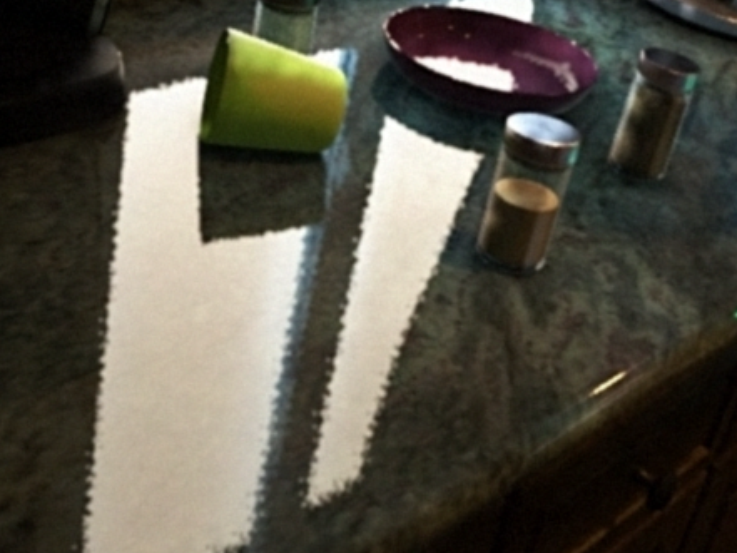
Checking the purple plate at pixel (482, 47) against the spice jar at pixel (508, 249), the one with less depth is the spice jar.
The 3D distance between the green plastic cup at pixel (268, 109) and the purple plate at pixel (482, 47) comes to 34.4 cm.
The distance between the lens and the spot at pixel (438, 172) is 84.2 cm.
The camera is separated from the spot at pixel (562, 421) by 63.1 cm.
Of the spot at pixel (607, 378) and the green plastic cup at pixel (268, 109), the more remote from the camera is the green plastic cup at pixel (268, 109).
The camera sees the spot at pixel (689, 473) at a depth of 92.2 cm.
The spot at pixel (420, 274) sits 72.3 cm from the camera.
